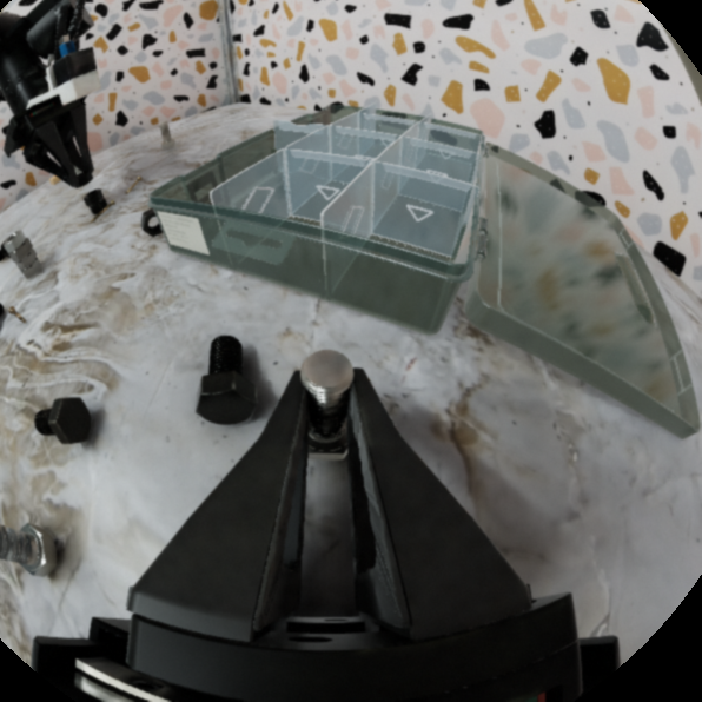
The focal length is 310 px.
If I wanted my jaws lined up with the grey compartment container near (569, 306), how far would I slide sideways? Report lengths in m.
right 0.143 metres

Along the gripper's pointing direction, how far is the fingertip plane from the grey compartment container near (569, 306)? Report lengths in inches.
about 2.1 inches

